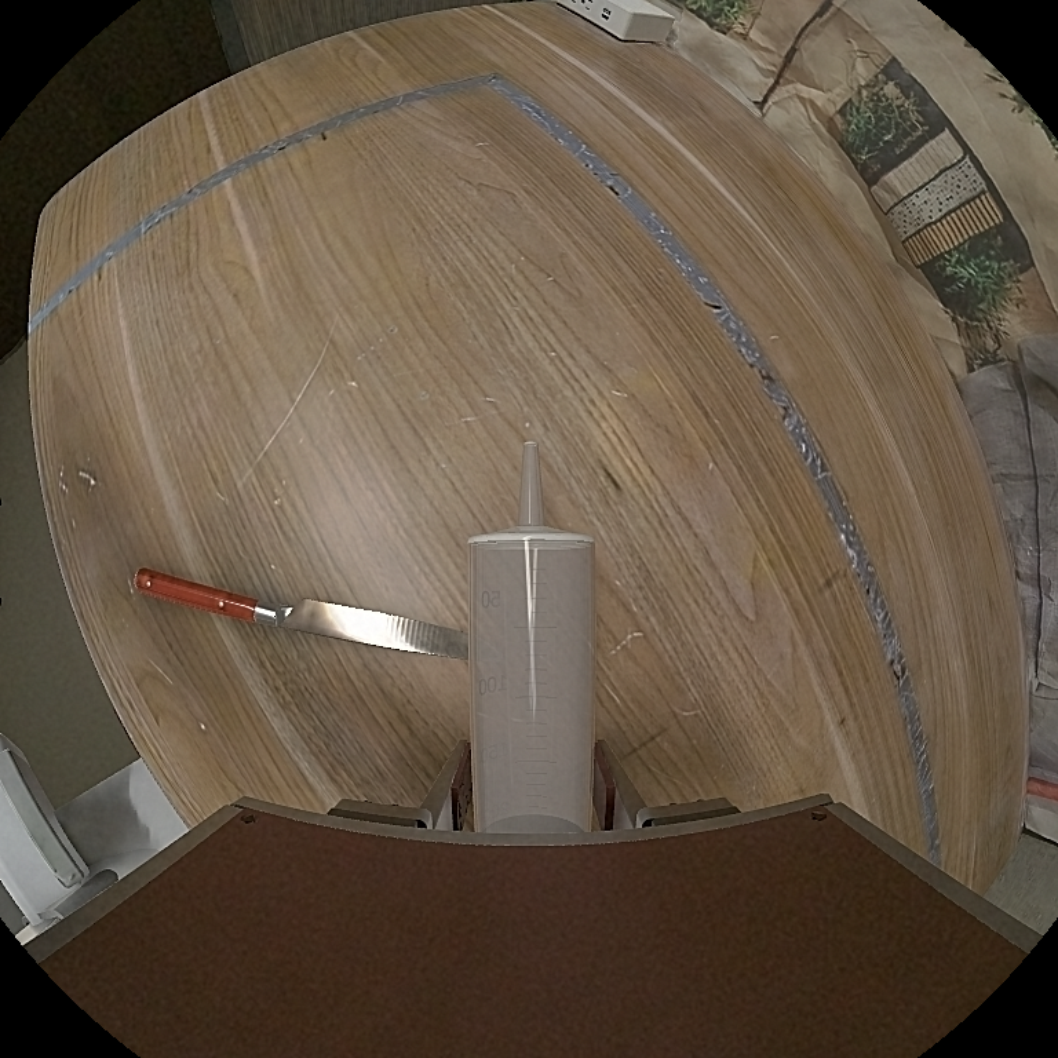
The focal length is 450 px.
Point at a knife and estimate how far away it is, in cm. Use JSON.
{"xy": [212, 598], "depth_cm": 19.0}
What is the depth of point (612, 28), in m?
0.281
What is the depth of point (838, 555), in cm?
25.4
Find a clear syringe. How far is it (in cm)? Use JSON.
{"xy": [546, 790], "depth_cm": 13.7}
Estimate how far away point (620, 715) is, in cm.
22.4
